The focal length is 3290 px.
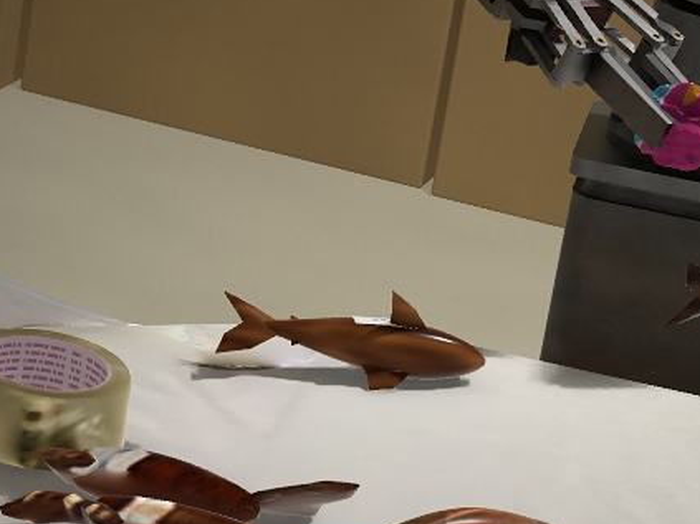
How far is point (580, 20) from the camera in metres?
1.95

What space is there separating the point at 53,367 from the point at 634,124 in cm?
39.2

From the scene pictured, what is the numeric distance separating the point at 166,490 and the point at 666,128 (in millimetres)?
358

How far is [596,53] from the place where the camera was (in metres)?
1.94

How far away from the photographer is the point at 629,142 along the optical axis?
7.955ft

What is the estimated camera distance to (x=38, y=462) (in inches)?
76.84

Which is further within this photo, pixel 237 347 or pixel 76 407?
pixel 237 347

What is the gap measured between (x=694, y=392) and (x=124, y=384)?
605mm

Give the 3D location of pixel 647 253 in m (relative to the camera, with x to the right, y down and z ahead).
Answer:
(0.219, -0.006, 2.415)

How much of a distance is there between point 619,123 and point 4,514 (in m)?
0.76

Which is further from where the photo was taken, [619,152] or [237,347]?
[619,152]

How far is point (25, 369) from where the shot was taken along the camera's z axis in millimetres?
2027

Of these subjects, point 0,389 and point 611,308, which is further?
point 611,308

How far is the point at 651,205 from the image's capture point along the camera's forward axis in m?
2.41

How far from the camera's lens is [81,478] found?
190.9 cm

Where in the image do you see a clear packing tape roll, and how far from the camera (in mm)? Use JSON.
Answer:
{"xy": [73, 399], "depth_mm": 1945}

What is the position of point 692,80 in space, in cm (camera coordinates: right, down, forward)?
(25.1, -13.3, 240.3)

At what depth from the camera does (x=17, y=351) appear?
2020mm
